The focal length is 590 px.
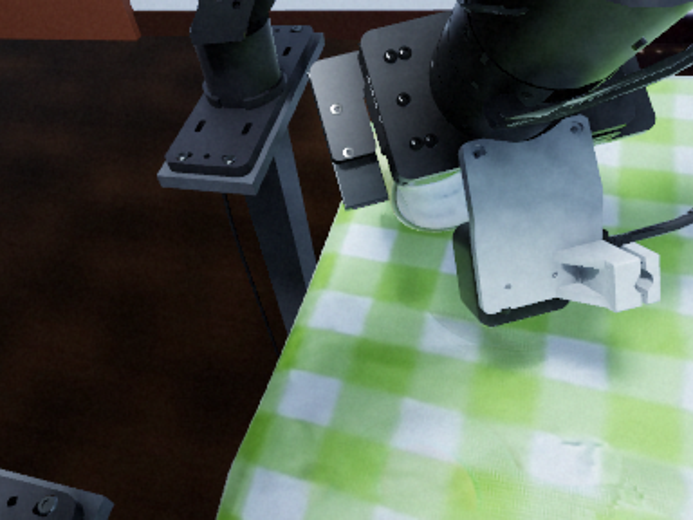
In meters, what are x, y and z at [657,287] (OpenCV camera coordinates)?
(0.115, 0.010, 0.224)

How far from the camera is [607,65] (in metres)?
0.17

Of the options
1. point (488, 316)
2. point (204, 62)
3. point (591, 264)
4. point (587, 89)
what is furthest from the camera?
point (204, 62)

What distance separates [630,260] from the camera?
21.9 cm

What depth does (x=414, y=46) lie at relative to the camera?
0.800 feet

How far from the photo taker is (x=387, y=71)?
0.24 meters

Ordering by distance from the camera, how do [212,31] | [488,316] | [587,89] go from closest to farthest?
[587,89]
[488,316]
[212,31]

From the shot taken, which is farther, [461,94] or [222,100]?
[222,100]

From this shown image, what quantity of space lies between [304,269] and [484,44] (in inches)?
19.04

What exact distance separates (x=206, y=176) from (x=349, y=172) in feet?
0.68

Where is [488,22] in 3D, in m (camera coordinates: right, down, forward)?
(0.042, -0.070, 0.176)

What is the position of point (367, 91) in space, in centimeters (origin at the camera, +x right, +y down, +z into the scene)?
(0.9, -7.2, 25.2)

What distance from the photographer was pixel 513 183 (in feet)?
0.76

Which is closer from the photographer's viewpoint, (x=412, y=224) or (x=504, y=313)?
(x=504, y=313)

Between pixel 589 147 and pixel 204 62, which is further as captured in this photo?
pixel 204 62

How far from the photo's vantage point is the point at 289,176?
568 millimetres

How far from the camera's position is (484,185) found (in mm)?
231

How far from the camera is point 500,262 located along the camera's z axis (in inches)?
9.29

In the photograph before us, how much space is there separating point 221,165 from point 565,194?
27.0cm

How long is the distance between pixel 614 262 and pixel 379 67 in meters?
0.12

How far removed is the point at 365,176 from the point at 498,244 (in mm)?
67

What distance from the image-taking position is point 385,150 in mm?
249
